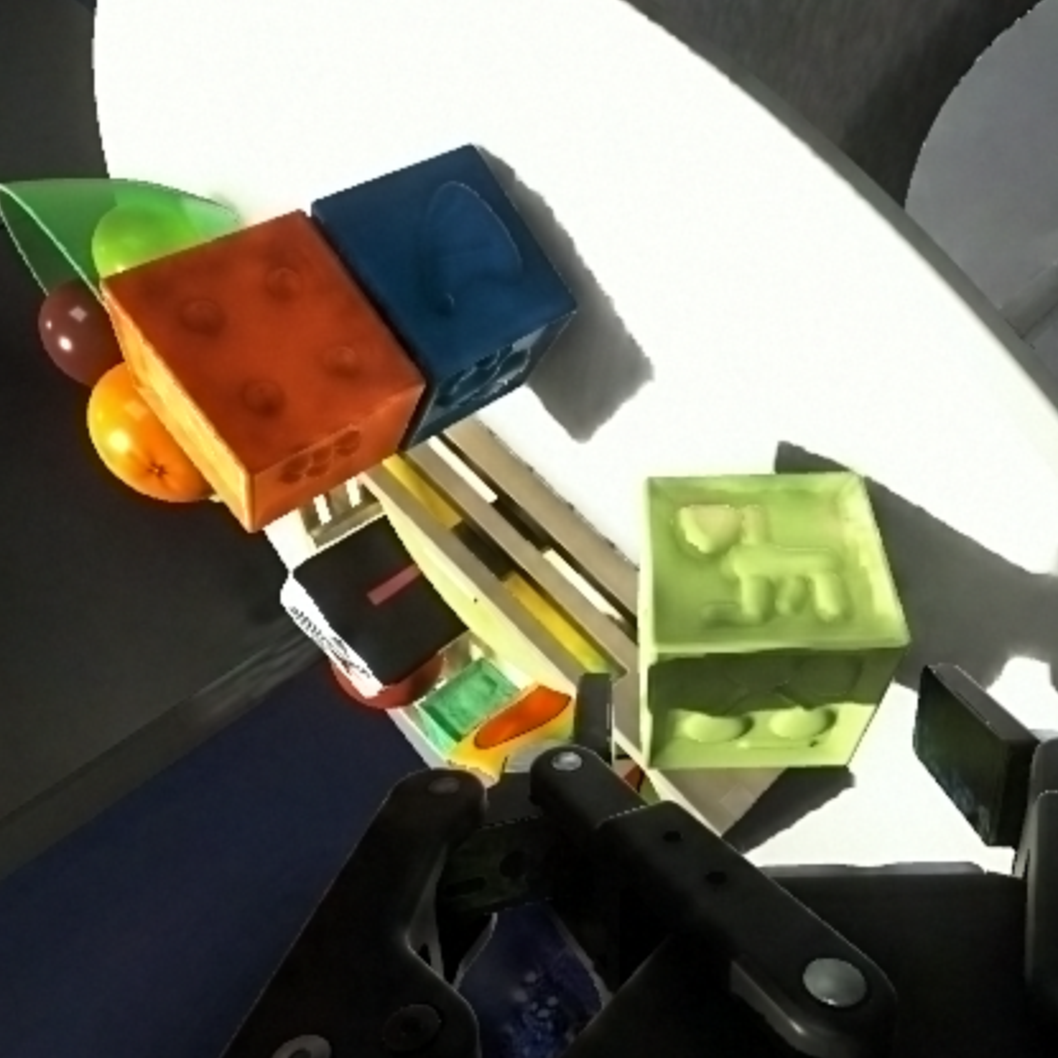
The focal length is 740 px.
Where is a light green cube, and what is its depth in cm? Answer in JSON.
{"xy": [811, 579], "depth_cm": 16.4}
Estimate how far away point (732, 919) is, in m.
0.078
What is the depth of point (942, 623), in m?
0.193
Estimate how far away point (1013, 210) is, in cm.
105.4
